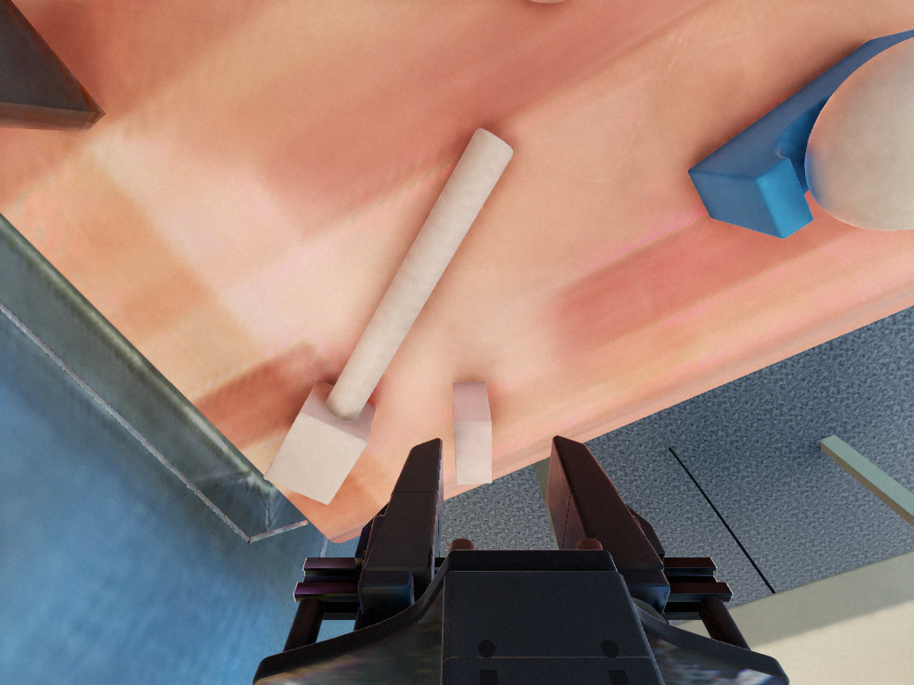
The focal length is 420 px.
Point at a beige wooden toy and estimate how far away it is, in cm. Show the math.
Location: (304, 452)
Endpoints: (297, 492), (496, 136)
Size in pixels = √((496 − 297)² + (492 − 136)²) = 408 px
Real size ≈ 14.0 cm
Depth = focal length × real size ÷ size in pixels = 420 × 14.0 ÷ 408 = 14.4 cm
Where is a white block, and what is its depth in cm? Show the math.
Location: (465, 398)
Endpoints: (470, 381), (474, 484)
Size in pixels = √((474 − 470)² + (484 − 381)²) = 103 px
Real size ≈ 3.9 cm
Depth = focal length × real size ÷ size in pixels = 420 × 3.9 ÷ 103 = 15.9 cm
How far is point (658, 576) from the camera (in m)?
0.089
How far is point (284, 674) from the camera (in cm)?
7.9
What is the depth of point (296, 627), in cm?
8.9
